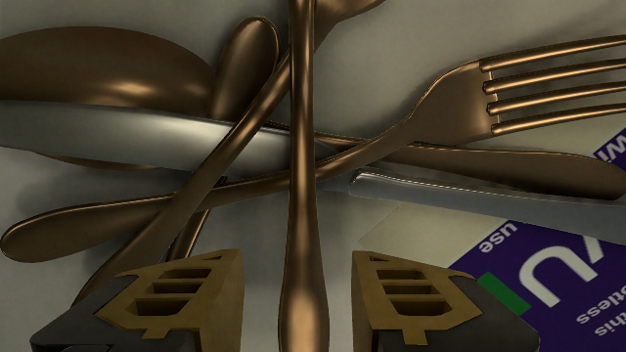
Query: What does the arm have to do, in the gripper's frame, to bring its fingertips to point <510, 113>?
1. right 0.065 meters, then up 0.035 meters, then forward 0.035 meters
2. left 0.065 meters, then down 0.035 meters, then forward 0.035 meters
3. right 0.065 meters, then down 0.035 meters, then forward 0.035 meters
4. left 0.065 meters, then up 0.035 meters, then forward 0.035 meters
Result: 1
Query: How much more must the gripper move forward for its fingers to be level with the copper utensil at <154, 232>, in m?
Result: 0.019 meters
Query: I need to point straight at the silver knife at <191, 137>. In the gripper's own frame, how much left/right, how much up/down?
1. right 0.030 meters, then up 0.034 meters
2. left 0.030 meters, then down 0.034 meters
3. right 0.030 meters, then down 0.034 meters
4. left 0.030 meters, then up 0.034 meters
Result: 4
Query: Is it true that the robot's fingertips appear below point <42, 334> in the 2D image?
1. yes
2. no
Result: 2
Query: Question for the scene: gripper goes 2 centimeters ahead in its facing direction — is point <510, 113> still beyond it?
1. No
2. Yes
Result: 2
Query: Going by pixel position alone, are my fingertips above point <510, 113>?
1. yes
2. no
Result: 2
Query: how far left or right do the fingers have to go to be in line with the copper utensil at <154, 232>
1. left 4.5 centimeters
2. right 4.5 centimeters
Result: 1
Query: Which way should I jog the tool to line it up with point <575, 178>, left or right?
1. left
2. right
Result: 2
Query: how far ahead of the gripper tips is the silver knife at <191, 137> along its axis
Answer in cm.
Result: 1.6 centimeters
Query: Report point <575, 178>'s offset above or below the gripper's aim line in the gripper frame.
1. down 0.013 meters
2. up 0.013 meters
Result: 2
